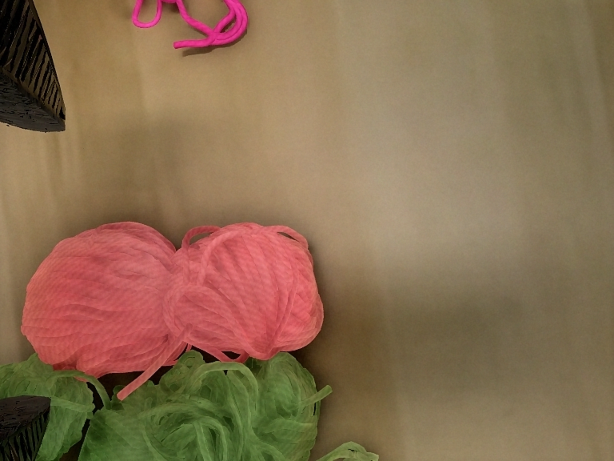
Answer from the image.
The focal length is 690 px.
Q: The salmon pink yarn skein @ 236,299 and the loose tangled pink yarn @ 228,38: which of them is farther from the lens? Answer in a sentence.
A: Of the salmon pink yarn skein @ 236,299 and the loose tangled pink yarn @ 228,38, the more remote from the camera is the loose tangled pink yarn.
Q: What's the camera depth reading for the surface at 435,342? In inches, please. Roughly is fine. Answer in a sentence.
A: The surface at 435,342 appears at a camera distance of 10 inches.
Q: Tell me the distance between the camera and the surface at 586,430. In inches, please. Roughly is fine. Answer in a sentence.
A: The camera sees the surface at 586,430 at a depth of 10 inches.
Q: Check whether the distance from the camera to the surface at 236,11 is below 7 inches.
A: No.
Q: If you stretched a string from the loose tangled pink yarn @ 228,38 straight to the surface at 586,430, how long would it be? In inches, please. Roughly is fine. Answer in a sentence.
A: The Euclidean distance from the loose tangled pink yarn @ 228,38 to the surface at 586,430 measures 8 inches.
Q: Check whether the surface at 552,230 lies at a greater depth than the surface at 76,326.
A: Yes.
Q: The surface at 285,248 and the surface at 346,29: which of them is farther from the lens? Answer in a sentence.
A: Of the surface at 285,248 and the surface at 346,29, the camera is farther from the surface at 346,29.
